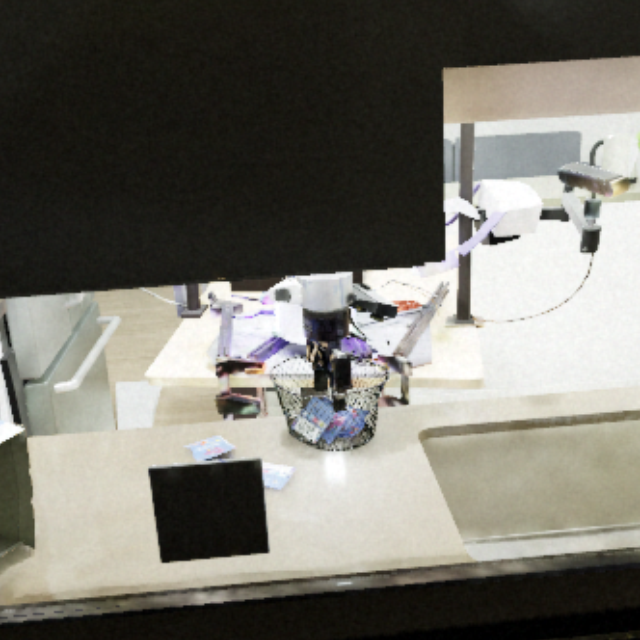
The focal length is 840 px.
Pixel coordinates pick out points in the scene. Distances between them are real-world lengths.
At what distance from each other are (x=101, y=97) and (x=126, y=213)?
9.3 centimetres

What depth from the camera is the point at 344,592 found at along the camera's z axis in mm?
824

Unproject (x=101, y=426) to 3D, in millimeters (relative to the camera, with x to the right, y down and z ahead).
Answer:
(-809, 396, 3107)

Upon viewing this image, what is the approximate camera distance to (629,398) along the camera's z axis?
146.2 centimetres

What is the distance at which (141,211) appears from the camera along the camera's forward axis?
2.273 ft

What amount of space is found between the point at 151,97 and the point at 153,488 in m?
0.357

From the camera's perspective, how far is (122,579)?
104.1cm

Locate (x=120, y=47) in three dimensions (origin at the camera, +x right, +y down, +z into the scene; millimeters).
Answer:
(-154, -211, 654)

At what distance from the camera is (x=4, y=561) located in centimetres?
109.1

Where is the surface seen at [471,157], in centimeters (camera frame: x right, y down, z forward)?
(32.7, -35.2, 182.5)

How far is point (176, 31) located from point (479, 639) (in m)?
0.665

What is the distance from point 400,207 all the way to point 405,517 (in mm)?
565

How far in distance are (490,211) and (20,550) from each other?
3.867 ft

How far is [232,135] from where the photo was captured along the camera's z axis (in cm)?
68.0

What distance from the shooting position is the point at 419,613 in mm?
857

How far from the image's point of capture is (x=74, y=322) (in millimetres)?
2848

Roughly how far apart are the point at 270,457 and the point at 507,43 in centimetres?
80.8

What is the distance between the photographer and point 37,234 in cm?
69.2
